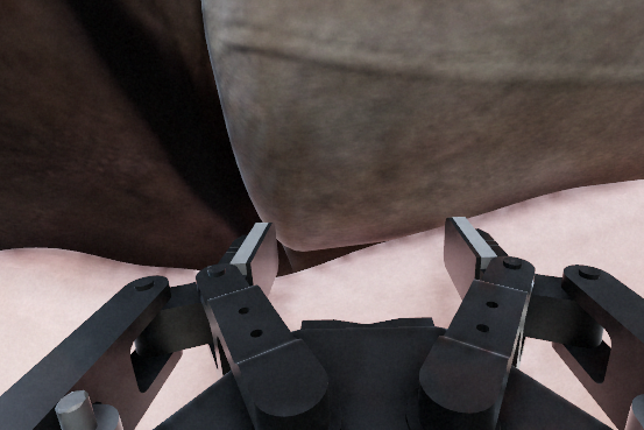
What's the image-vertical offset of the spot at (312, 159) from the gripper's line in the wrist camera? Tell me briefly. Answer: Estimate: 3.3 cm up.
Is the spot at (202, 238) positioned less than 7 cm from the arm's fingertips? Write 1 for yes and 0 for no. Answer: 0
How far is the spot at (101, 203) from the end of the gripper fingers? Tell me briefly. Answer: 13.9 cm away.
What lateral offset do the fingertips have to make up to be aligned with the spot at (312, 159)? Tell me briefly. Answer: Roughly 1.9 cm to the left.
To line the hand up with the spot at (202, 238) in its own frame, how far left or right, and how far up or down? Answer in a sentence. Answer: Go 9.8 cm to the left and 3.4 cm down.
